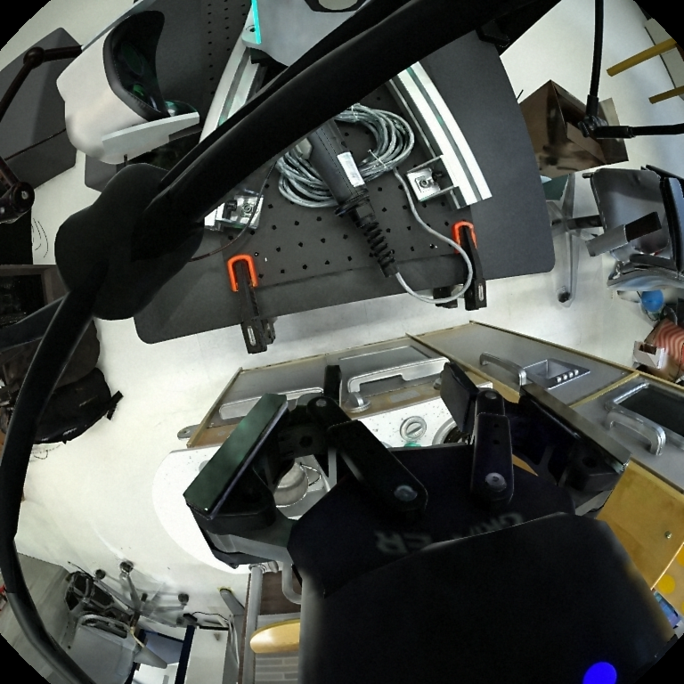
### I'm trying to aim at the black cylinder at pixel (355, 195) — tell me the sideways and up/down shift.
11mm left and 115mm up

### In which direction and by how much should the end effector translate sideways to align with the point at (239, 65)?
142mm left

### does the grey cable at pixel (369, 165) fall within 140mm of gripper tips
no

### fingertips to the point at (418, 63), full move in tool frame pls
67mm right, 302mm up and 204mm forward

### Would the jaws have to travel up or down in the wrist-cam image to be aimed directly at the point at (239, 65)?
up

